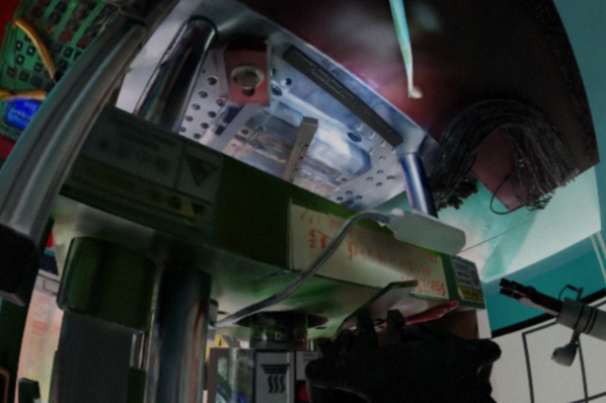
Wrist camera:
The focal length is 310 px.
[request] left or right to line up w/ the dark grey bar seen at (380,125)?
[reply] Right, as far as I can tell.
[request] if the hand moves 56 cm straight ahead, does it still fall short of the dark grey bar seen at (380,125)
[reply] No.
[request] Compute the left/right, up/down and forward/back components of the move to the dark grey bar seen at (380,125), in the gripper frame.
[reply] Go 5.5 cm to the right, 16.9 cm up and 22.7 cm forward.
